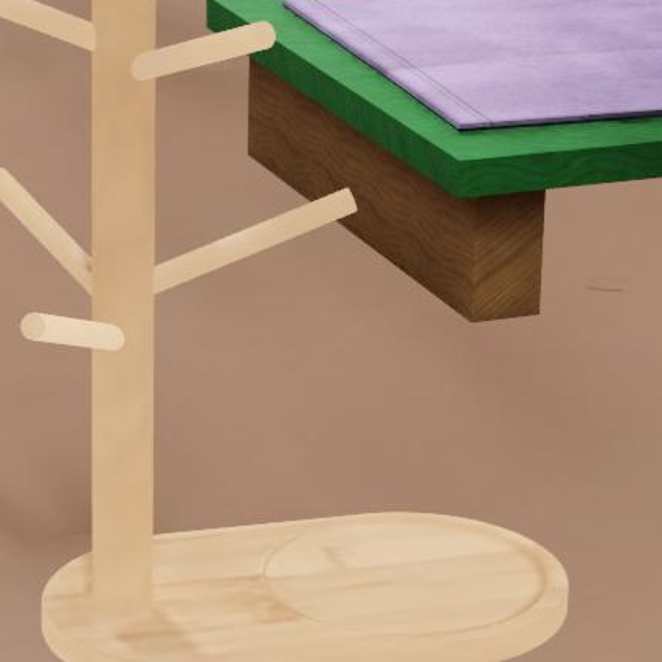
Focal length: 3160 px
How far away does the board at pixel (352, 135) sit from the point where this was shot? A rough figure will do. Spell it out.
one hundred seventy-seven centimetres
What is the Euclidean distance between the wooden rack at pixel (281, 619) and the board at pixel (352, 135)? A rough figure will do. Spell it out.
fifty-five centimetres
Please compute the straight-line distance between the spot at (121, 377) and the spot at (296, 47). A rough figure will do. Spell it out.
fifty-nine centimetres
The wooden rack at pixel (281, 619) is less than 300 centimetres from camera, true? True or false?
true
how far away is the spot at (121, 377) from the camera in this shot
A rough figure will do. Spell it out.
one hundred twenty-three centimetres
